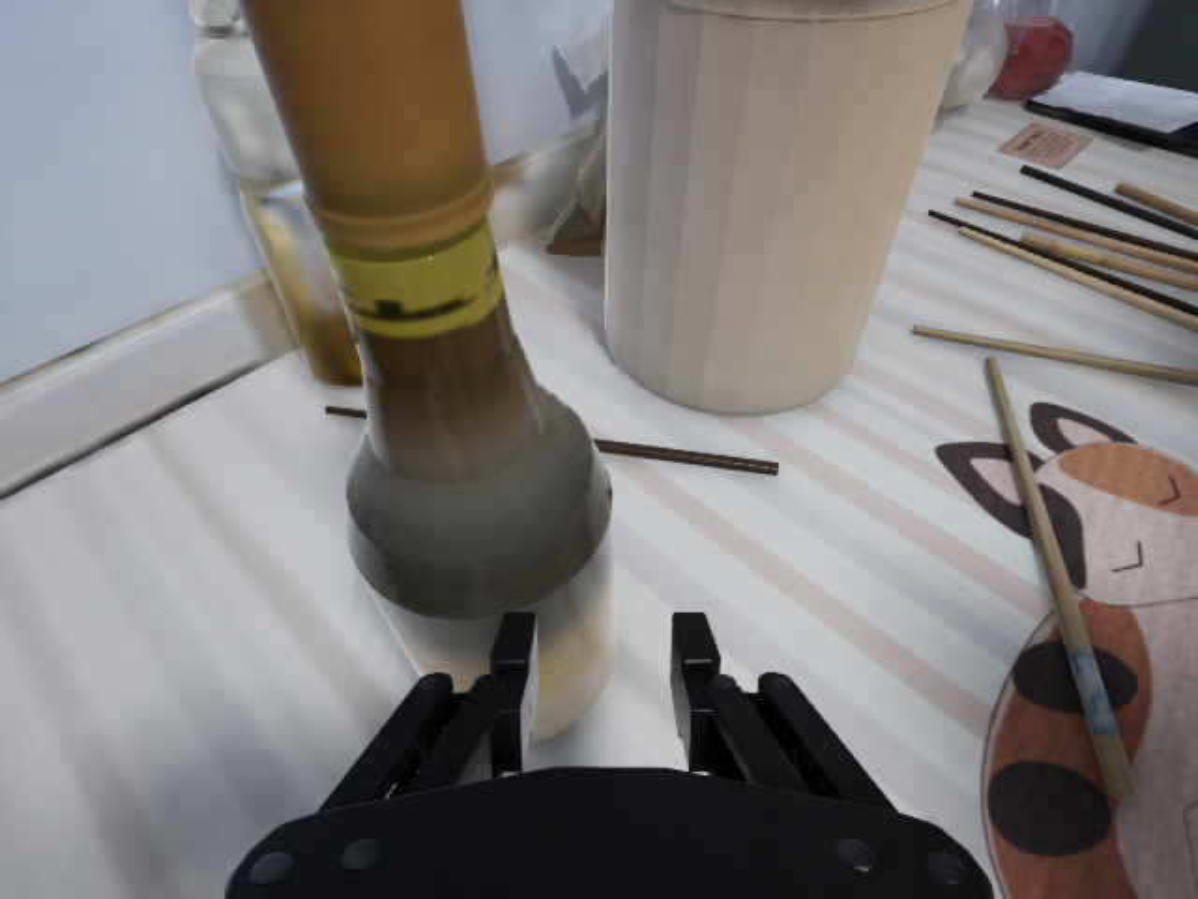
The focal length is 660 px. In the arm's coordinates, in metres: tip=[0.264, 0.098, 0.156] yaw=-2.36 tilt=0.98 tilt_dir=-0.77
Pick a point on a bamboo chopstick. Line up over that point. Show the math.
Bamboo chopstick: pixel (1086, 665)
Going straight down, the gripper lands at: (608, 799)
Error right in the picture ≈ 0.191 m
Error up in the picture ≈ 0.046 m
Picture right, in the arm's axes = (cos(yaw), sin(yaw)) = (cos(-2.36), sin(-2.36)) = (-0.710, -0.704)
Picture up, in the arm's axes = (-sin(yaw), cos(yaw)) = (0.704, -0.710)
Move = error right × picture right + error up × picture up = 0.191 × (-0.710, -0.704) + 0.046 × (0.704, -0.710) = (-0.103, -0.167) m
Target = tip + move = (0.264, 0.098) + (-0.103, -0.167) = (0.161, -0.069) m
Distance to move = √((-0.103)² + (-0.167)²) = 0.196 m
Already lined up (within 0.02 m)? 0.196 ≥ 0.02, so no
